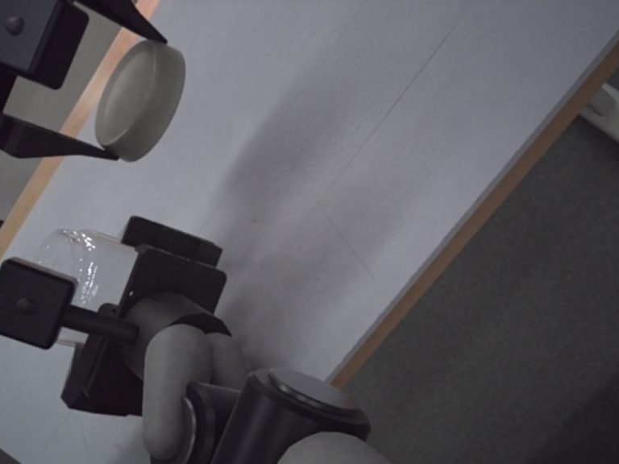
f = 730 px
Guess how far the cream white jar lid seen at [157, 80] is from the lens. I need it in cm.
45.7 cm from the camera.
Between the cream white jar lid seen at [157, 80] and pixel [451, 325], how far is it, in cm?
Best guess: 83.7 cm.
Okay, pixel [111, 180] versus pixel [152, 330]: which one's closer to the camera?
Closer: pixel [152, 330]
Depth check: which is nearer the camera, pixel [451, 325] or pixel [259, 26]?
It looks like pixel [259, 26] is nearer.
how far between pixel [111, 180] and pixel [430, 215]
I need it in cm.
Somewhere around 41.1 cm.
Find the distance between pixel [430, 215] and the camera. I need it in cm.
Close to 41.6 cm.
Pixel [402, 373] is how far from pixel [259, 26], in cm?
Approximately 76.8 cm.
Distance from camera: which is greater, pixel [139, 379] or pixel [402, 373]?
Pixel [402, 373], it's more distant.
